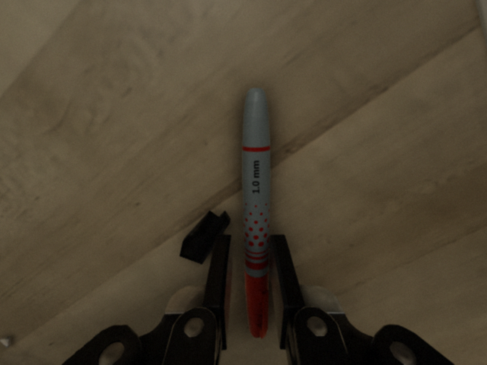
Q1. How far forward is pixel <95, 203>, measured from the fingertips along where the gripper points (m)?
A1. 0.010 m

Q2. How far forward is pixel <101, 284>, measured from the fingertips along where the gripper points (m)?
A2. 0.009 m

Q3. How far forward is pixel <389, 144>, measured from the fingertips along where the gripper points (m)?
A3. 0.009 m

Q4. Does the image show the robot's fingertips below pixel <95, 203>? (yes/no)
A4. yes

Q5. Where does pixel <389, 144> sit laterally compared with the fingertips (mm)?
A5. right by 62 mm

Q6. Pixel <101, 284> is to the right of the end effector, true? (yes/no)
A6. no

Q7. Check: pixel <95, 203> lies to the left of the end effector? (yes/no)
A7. yes

